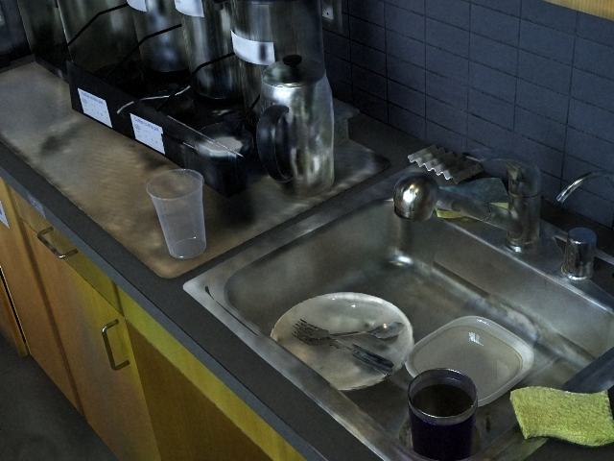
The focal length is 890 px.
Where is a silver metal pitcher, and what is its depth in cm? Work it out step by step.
Position in the image: (288, 120)
Edge pixels: (295, 54), (295, 197)
Span in pixels = 197 - 54 = 143 px
Actual span ≈ 23.7 cm
Depth = focal length × actual span / span in pixels = 890 × 23.7 / 143 = 147.5 cm
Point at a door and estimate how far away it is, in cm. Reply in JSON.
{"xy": [100, 338], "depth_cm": 172.0}
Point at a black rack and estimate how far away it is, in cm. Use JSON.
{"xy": [119, 98], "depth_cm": 167.6}
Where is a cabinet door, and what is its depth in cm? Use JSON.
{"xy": [207, 430], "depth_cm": 142.3}
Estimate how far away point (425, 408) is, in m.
1.124
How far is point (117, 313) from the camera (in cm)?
155.4
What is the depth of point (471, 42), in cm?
142.3
